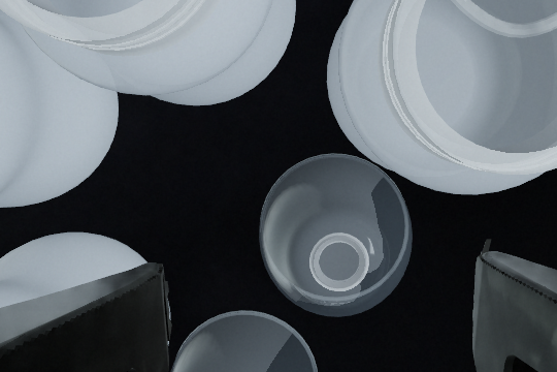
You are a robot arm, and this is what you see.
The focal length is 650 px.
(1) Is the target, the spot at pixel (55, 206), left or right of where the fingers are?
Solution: left
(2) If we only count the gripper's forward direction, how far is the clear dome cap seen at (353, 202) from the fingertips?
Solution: 57mm
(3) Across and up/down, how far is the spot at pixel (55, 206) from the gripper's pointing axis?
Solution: left: 81mm, down: 26mm
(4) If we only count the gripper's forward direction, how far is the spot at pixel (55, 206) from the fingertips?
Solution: 91mm
